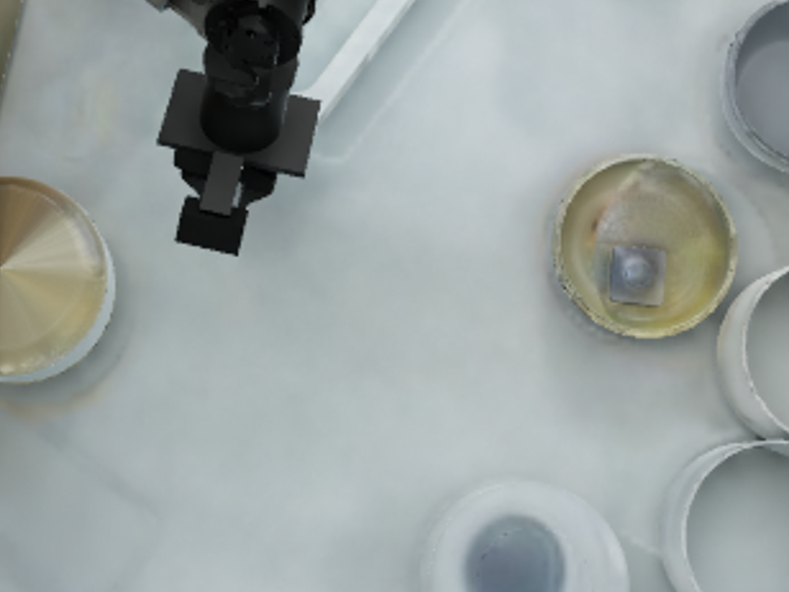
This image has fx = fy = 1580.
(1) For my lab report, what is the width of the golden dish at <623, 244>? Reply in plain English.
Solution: The golden dish at <623, 244> is roughly 0.5 ft across.
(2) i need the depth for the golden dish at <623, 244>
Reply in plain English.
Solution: The camera sees the golden dish at <623, 244> at a depth of 4.0 ft.
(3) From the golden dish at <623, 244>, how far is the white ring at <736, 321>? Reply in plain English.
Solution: The golden dish at <623, 244> and the white ring at <736, 321> sit about 0.3 ft from each other.
